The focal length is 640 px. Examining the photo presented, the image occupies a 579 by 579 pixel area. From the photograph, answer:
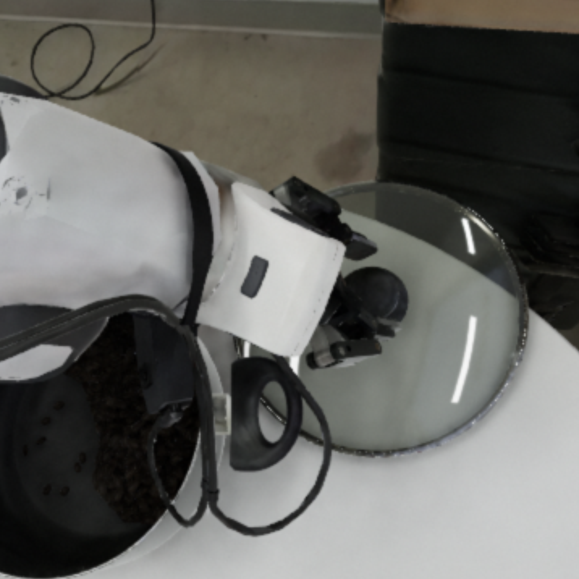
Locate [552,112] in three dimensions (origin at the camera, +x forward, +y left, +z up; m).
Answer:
(0.606, -0.228, 0.154)

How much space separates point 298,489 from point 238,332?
9.89 inches

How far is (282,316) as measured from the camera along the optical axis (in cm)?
31.5

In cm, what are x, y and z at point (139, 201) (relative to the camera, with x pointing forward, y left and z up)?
(28.0, 6.7, 3.8)

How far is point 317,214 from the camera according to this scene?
484 millimetres

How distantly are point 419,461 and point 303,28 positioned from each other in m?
1.297

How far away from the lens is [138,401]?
561mm

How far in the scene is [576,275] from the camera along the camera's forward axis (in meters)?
0.876

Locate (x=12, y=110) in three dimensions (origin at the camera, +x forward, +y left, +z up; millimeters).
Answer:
(249, 111, 70)

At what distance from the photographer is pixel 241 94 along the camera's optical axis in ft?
5.111

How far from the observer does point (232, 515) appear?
528mm

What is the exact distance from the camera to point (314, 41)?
1577mm

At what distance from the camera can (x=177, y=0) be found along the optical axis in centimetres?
156.8

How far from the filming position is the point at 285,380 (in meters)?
0.444
